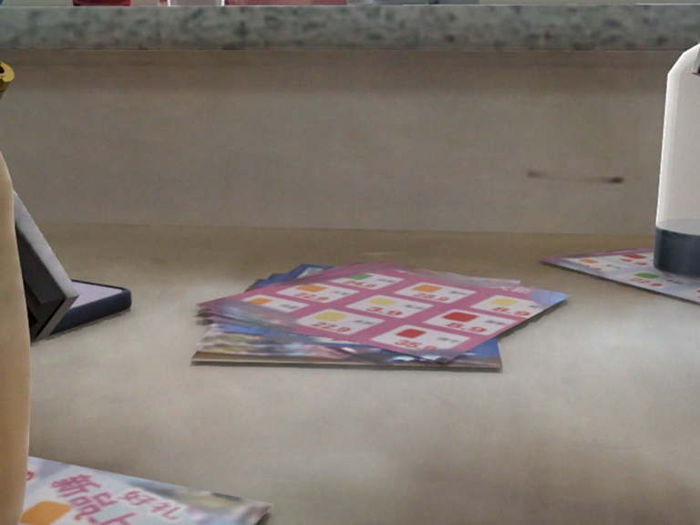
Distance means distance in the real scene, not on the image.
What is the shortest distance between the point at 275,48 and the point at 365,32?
66 mm

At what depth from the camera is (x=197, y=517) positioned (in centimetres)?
25.6

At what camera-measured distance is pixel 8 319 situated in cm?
21.7

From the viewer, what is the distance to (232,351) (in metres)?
0.40

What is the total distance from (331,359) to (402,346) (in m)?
0.03

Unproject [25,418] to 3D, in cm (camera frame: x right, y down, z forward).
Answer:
(-8.1, 3.9, 23.0)

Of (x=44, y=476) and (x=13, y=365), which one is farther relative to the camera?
(x=44, y=476)

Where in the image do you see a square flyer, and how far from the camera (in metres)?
(608, 262), 0.575 metres

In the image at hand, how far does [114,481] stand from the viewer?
27.8cm

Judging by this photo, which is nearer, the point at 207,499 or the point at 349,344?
the point at 207,499

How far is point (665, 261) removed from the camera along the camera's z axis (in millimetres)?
537

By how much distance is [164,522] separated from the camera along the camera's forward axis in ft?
0.83

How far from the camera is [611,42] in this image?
0.64 m

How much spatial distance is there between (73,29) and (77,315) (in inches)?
12.66

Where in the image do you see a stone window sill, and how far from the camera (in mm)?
(502, 19), 645 mm

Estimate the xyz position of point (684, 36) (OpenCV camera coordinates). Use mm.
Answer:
(231, -156, 634)

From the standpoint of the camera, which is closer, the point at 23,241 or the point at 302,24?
the point at 23,241

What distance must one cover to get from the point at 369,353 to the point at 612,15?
0.36m

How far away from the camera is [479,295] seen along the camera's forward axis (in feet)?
1.61
